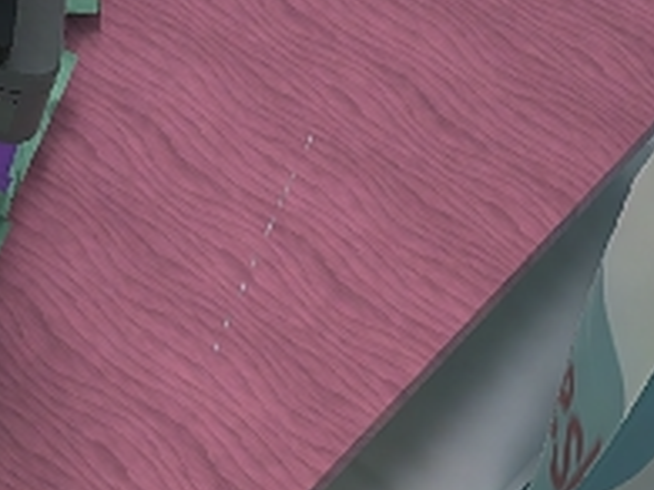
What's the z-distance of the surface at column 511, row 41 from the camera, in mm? 665 mm
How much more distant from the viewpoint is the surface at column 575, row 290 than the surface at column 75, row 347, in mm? 176 mm
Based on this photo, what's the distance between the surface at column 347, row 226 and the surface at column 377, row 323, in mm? 37 mm
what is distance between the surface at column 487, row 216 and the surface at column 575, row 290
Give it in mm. 116 mm
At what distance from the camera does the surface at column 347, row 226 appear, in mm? 598 mm
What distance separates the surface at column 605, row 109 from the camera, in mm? 656 mm
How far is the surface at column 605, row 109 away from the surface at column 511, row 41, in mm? 39 mm
